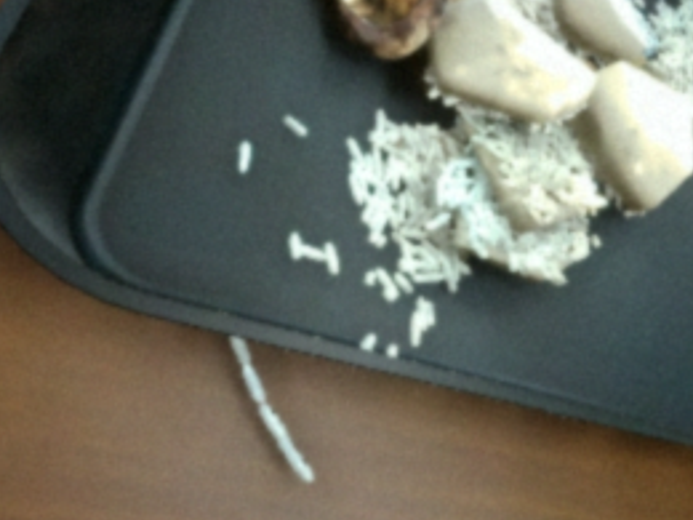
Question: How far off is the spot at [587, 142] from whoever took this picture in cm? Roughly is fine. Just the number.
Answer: 15

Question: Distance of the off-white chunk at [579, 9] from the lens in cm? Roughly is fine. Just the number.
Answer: 15

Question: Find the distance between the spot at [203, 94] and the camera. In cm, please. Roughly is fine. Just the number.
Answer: 13

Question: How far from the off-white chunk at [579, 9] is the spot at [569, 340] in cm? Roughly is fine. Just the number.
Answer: 9

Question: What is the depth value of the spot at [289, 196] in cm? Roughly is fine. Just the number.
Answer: 13

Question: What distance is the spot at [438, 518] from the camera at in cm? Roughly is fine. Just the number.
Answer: 13

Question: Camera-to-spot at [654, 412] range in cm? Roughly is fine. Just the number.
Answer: 15

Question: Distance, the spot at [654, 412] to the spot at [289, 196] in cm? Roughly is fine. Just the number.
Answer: 11

